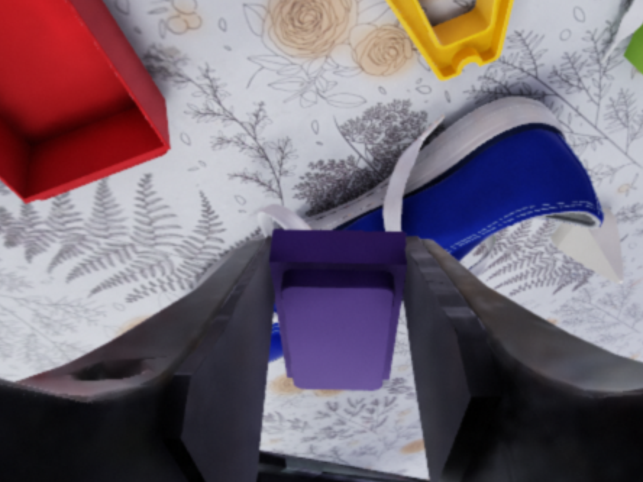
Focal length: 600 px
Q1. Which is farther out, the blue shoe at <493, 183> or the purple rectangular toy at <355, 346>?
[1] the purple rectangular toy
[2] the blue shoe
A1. 2

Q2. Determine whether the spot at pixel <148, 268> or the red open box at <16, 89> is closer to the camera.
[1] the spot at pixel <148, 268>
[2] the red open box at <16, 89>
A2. 2

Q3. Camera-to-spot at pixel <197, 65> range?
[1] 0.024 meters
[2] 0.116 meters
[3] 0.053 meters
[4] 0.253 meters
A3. 4

